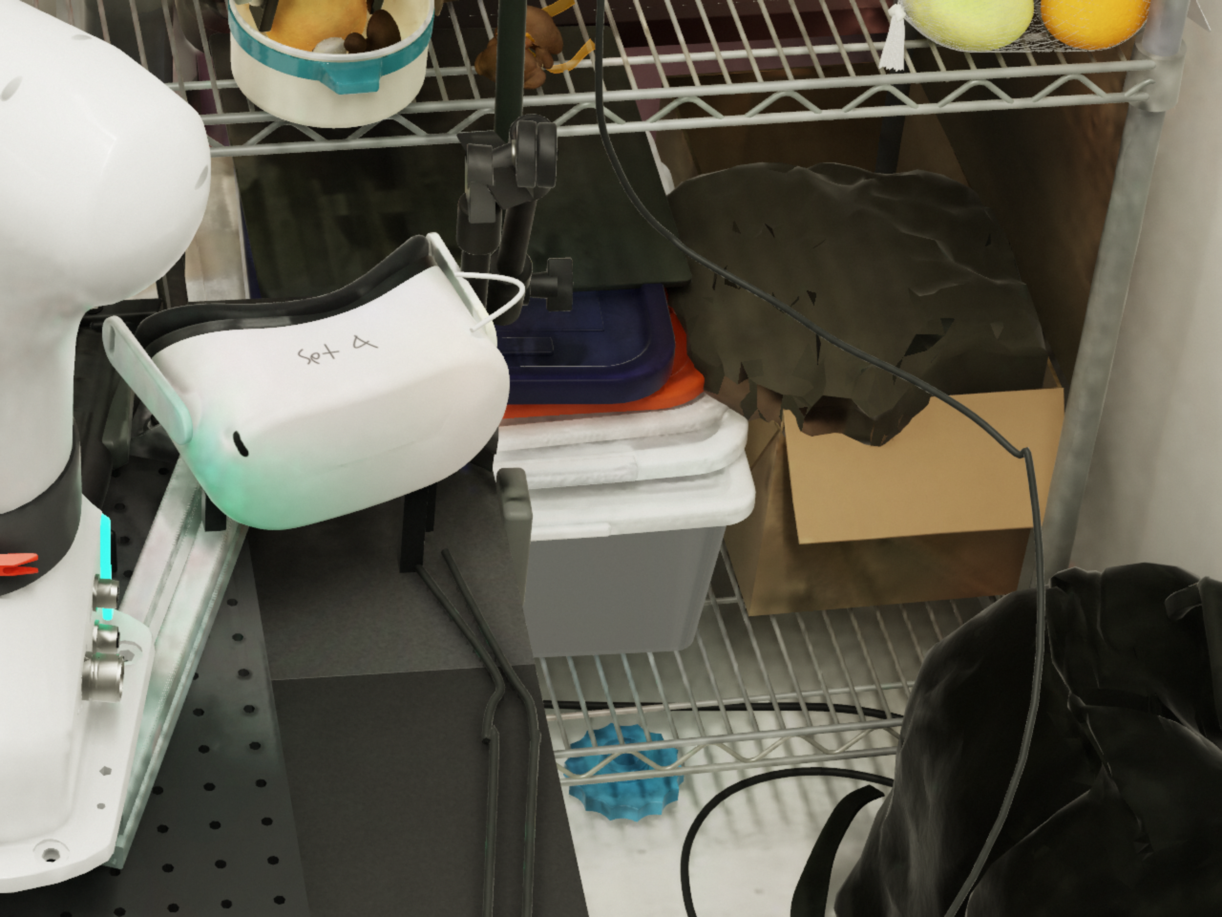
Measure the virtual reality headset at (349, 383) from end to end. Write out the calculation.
True size ≈ 17.0 cm
Endpoints: (167, 432), (497, 344)
Apparent size = √((497 − 167)² + (432 − 344)²) = 342 px
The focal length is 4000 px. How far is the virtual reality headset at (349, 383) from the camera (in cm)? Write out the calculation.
Depth = focal length × true size ÷ apparent size = 4000 × 17.0 ÷ 342 = 198.8 cm
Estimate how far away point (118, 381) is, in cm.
212.8
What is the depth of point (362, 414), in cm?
197.0
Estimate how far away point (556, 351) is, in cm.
285.2
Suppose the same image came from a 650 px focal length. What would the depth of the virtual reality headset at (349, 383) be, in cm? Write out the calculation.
Depth = focal length × true size ÷ apparent size = 650 × 17.0 ÷ 342 = 32.3 cm
